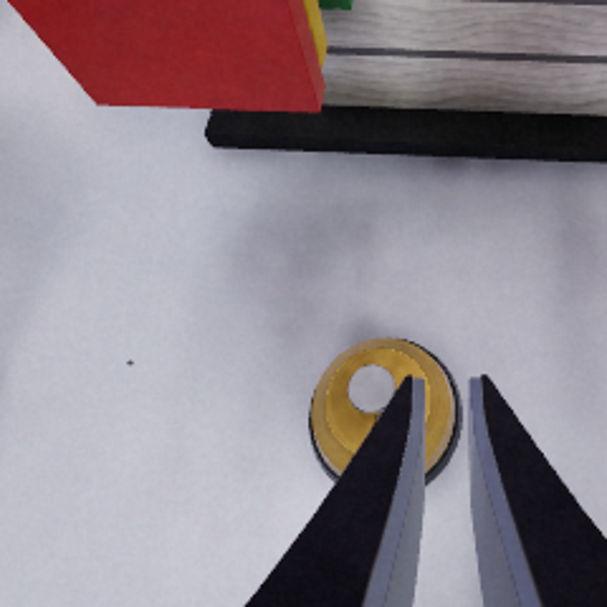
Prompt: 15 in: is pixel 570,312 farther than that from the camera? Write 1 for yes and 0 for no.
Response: 0

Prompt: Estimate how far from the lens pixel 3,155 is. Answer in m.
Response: around 0.266 m

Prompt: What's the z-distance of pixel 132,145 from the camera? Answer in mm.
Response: around 251 mm

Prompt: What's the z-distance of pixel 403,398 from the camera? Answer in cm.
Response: around 8.0 cm

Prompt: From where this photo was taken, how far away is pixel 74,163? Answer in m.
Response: around 0.254 m

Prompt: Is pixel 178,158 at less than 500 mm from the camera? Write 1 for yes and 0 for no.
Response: 1

